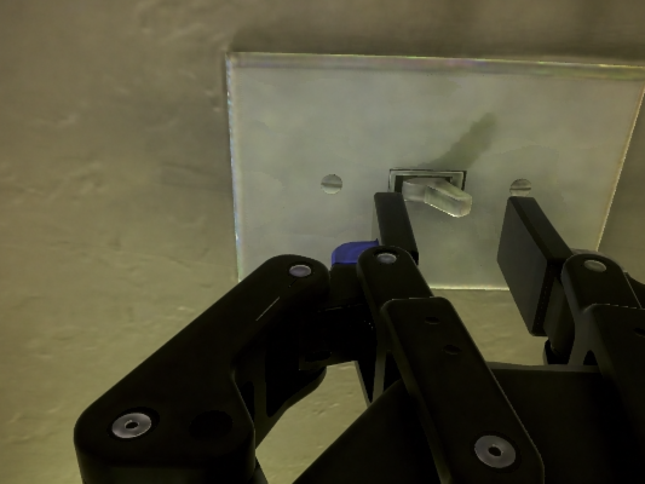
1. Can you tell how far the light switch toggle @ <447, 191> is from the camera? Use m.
0.185 m
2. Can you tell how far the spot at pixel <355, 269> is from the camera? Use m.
0.131 m
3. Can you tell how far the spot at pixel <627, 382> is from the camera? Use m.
0.086 m
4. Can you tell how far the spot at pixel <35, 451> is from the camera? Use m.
0.262 m
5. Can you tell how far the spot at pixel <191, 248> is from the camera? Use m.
0.208 m
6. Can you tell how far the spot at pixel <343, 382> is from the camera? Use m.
0.239 m
